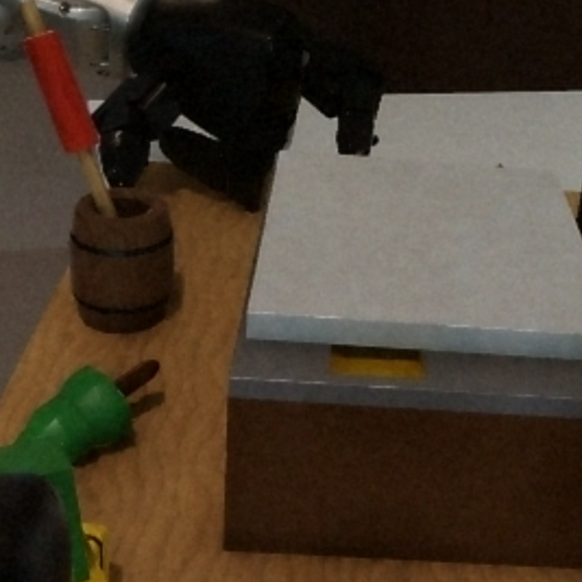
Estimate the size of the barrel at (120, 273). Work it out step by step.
Physical span ≈ 6.2 cm
Opposite edges: (120, 187), (120, 333)
Apparent span = 333 − 187 = 146 px
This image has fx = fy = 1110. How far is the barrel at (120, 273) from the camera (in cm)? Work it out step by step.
Distance from the camera = focal length × physical span ÷ apparent span = 1110 × 6.2 ÷ 146 = 47.1 cm
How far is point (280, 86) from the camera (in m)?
0.584
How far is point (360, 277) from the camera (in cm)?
37.2
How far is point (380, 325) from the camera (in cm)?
34.8
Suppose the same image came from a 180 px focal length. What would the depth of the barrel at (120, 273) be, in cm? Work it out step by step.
Distance from the camera = focal length × physical span ÷ apparent span = 180 × 6.2 ÷ 146 = 7.6 cm
